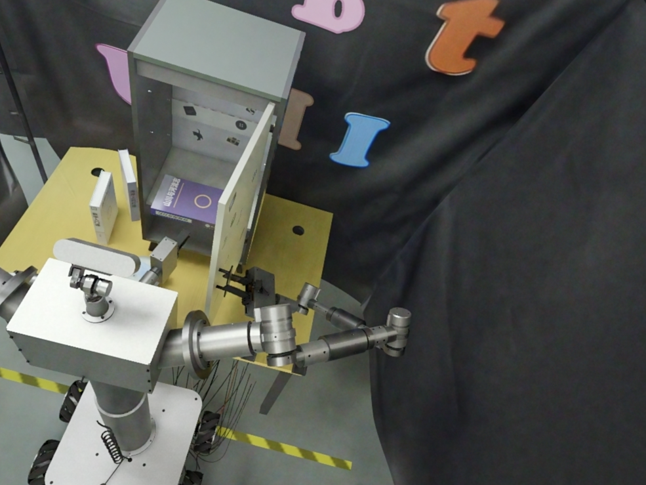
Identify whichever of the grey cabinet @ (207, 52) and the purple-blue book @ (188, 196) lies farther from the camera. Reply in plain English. Given the grey cabinet @ (207, 52) and the purple-blue book @ (188, 196), the farther one from the lens is the purple-blue book.
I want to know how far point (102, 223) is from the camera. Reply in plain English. The camera is separated from point (102, 223) by 1.79 metres.
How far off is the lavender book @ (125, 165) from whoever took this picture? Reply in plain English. The lavender book @ (125, 165) is at a depth of 1.84 metres.
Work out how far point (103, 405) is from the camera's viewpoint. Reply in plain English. The z-distance from the camera to point (103, 405) is 1.44 metres.
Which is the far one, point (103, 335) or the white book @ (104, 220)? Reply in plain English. Measured from the camera, the farther of point (103, 335) and the white book @ (104, 220) is the white book @ (104, 220).
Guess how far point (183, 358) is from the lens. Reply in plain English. The camera depth at point (183, 358) is 1.08 metres.
